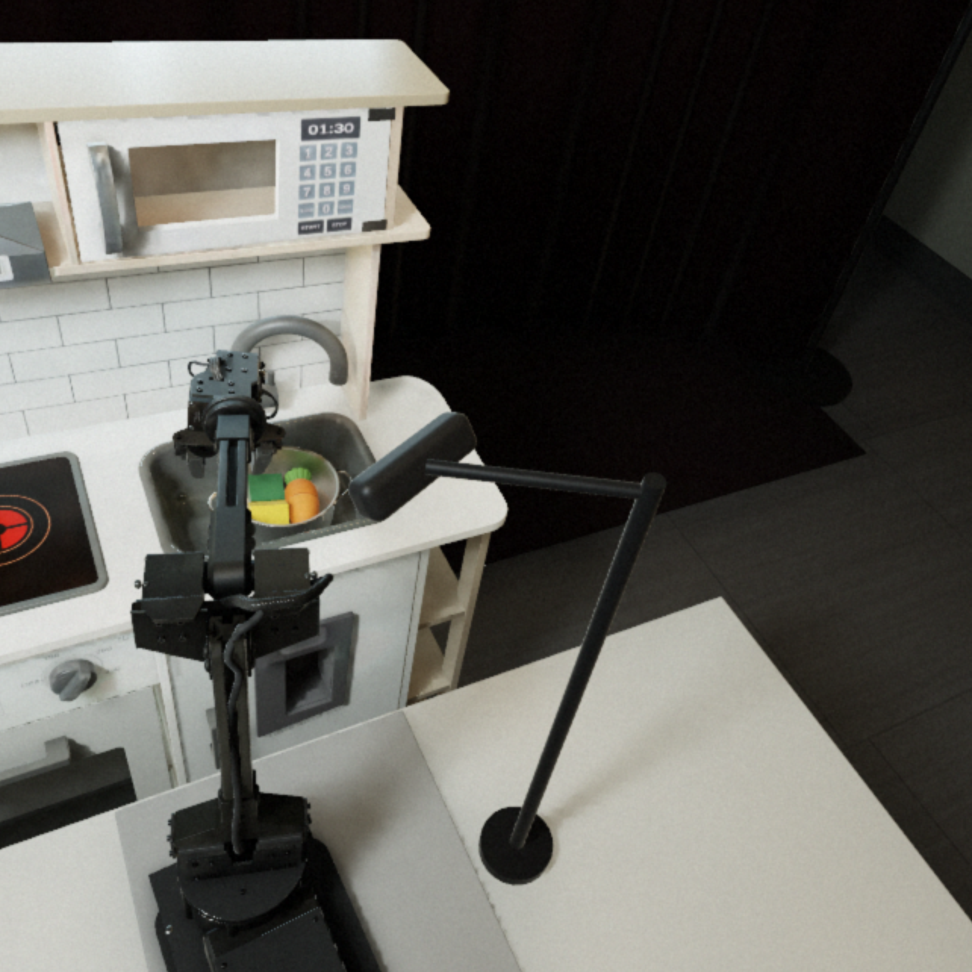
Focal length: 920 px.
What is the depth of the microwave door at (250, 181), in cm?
77.3
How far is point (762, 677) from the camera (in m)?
1.063
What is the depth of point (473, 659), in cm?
152.7
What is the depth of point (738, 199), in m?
2.036
